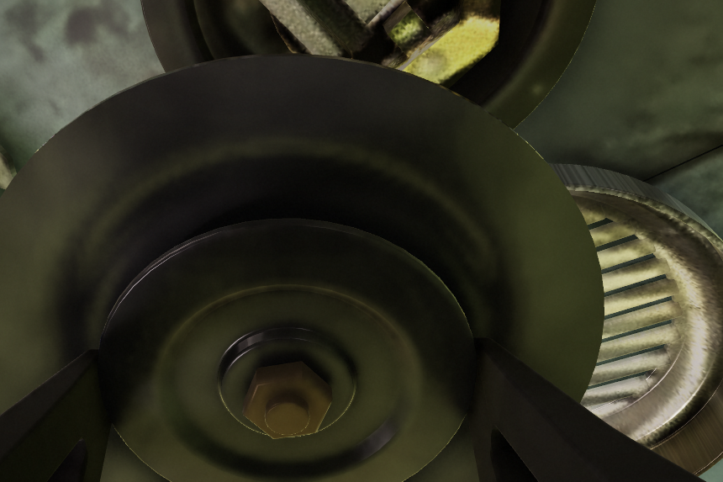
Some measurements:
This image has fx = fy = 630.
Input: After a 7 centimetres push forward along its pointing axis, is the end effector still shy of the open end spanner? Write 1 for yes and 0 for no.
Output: 1
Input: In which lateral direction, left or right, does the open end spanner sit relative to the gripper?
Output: left
